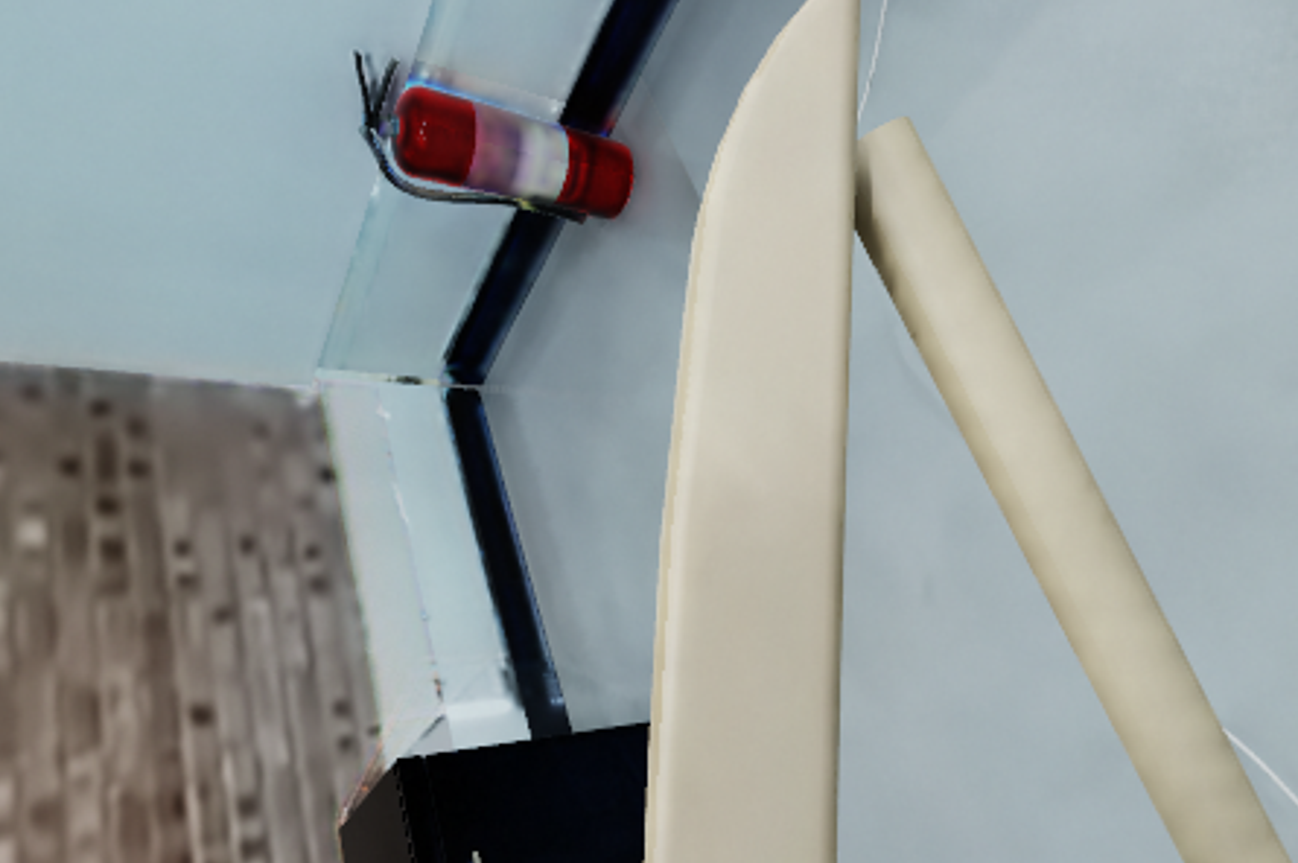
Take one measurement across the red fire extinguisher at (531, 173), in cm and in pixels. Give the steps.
Real size: about 46.3 cm
Edge pixels: (362, 112), (624, 207)
Size in pixels = sqrt((624 - 362)^2 + (207 - 112)^2) = 279 px
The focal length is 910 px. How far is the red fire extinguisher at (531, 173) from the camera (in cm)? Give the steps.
Depth = focal length * real size / size in pixels = 910 * 46.3 / 279 = 151.0 cm
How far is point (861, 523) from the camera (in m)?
1.206
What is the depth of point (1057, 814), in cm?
98.4
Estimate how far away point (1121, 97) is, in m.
0.907
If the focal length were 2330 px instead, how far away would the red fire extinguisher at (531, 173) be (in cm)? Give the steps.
Depth = focal length * real size / size in pixels = 2330 * 46.3 / 279 = 386.7 cm
